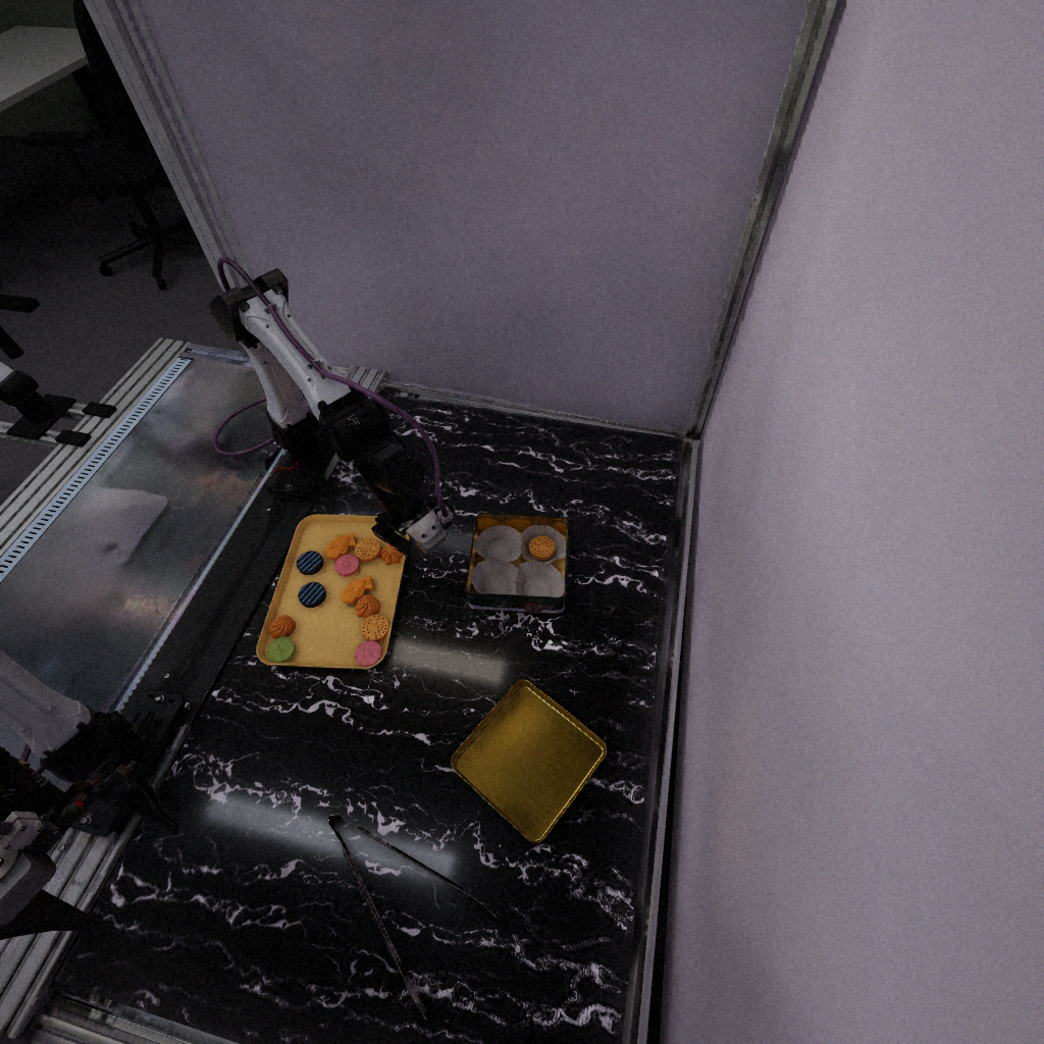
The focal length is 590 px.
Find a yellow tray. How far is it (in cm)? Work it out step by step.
Location: (333, 620)
Edges: (278, 581), (396, 605)
Apparent span = sqrt((396 - 278)^2 + (605 - 581)^2) = 120 px
Physical span ≈ 22.3 cm
Depth = focal length * physical span / apparent span = 590 * 22.3 / 120 = 109.6 cm
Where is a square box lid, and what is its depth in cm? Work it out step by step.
Location: (533, 732)
Edges: (490, 806), (568, 712)
Apparent span = sqrt((568 - 490)^2 + (806 - 712)^2) = 122 px
Physical span ≈ 17.7 cm
Depth = focal length * physical span / apparent span = 590 * 17.7 / 122 = 85.6 cm
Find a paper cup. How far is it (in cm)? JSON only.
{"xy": [498, 545], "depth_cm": 110.3}
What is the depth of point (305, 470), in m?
1.187
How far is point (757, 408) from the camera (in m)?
0.814
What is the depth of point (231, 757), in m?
0.892
